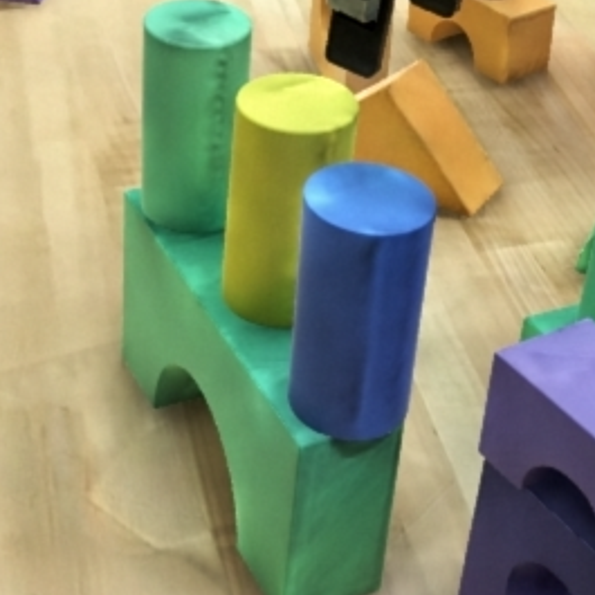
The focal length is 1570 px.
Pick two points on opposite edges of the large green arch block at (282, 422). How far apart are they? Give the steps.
True size ≈ 14.4 cm
Edges: (167, 229), (381, 588)
Apparent size = √((381 - 167)² + (588 - 229)²) = 418 px
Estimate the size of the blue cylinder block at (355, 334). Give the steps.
True size ≈ 8.3 cm
Edges: (345, 439), (373, 164)
Apparent size = √((373 - 345)² + (439 - 164)²) = 276 px
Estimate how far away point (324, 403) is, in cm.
46.2
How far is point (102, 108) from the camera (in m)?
0.77
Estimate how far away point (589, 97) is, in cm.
84.2
